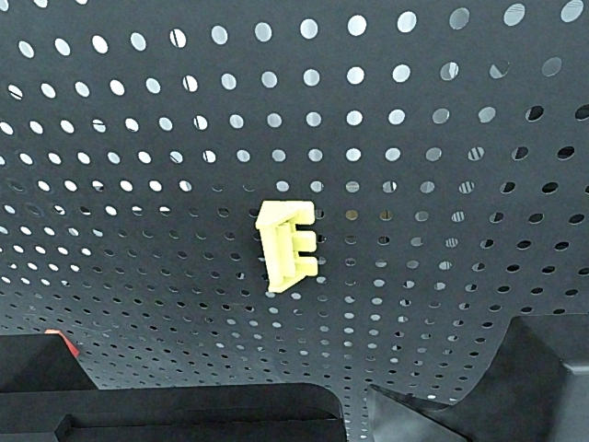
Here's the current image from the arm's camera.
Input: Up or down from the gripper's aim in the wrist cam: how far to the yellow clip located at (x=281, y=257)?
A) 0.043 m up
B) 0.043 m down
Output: A
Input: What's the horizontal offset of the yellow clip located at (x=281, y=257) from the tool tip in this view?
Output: 0.009 m to the left.
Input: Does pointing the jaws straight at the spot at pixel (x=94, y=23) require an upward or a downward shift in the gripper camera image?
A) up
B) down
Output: A
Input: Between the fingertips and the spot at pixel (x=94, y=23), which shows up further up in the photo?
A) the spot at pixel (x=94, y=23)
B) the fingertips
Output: A
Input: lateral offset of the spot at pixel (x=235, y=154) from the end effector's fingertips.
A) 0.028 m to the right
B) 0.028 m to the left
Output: B
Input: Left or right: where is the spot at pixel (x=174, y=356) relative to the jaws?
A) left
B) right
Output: A
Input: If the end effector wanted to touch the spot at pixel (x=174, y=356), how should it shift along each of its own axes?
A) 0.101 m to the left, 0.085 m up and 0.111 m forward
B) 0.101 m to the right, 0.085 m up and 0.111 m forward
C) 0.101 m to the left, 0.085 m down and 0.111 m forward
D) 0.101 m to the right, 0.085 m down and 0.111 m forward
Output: C
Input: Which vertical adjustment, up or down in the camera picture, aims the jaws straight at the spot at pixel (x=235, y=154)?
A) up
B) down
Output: A
